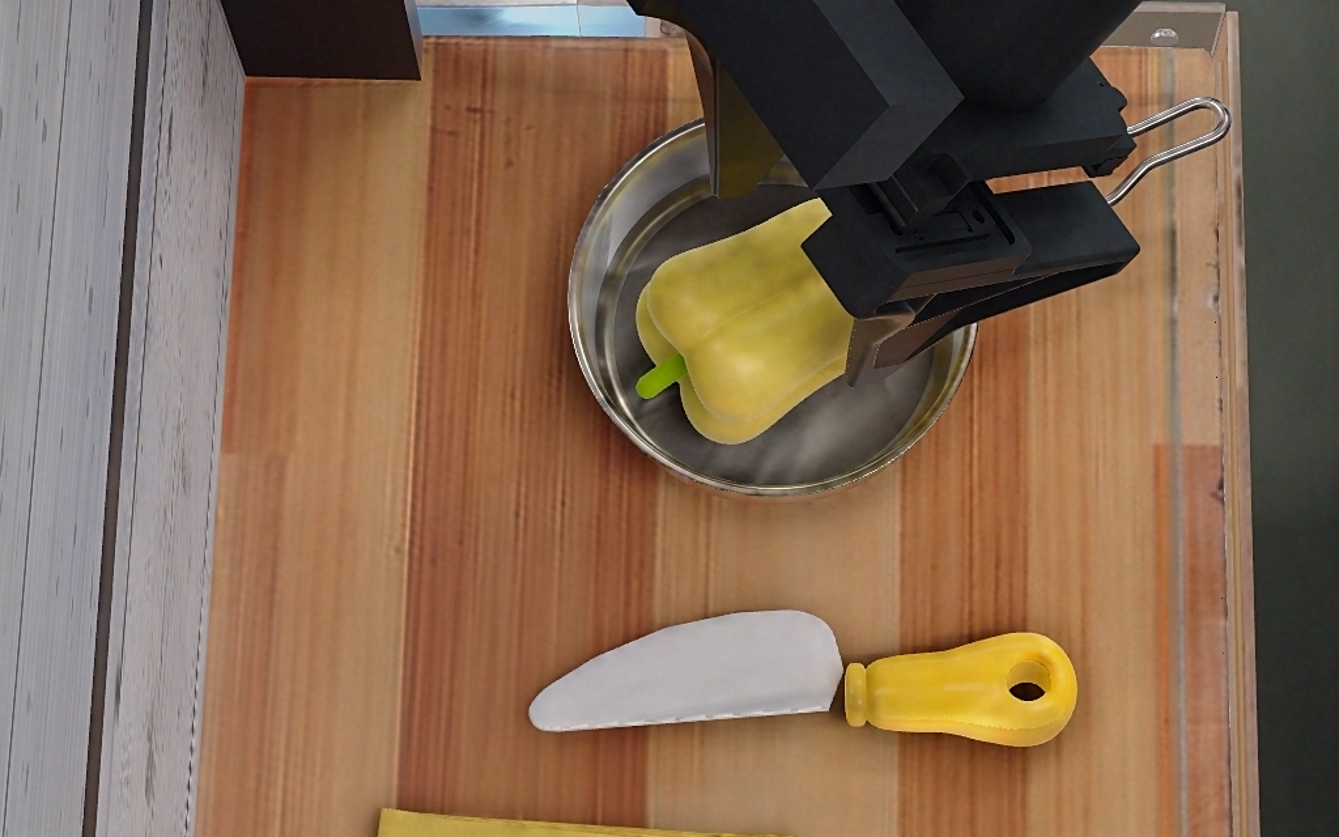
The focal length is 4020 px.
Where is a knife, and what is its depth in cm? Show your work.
Pixel: (644, 689)
Opposite edges: (559, 679), (840, 657)
Span in the image = sqrt((840 - 559)^2 + (679 - 657)^2) = 282 px
Physical span ≈ 6.8 cm
Distance = focal length * physical span / span in the image = 4020 * 6.8 / 282 = 96.9 cm
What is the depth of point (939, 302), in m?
0.90
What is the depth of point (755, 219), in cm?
100.5
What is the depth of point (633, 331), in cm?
99.7
